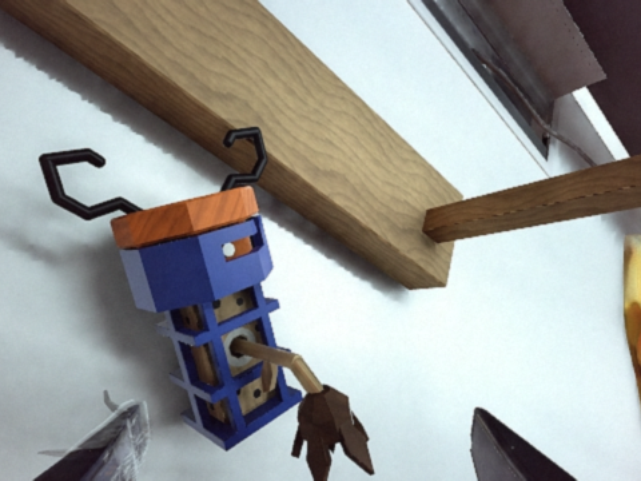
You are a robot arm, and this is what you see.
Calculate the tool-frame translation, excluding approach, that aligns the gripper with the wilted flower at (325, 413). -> Right 5mm / down 25mm.
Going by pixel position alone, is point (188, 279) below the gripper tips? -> No.
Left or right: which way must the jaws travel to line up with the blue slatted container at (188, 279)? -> Left.
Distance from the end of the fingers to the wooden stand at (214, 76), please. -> 152mm.
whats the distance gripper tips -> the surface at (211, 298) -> 68mm.
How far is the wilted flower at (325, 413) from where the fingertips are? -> 42mm.
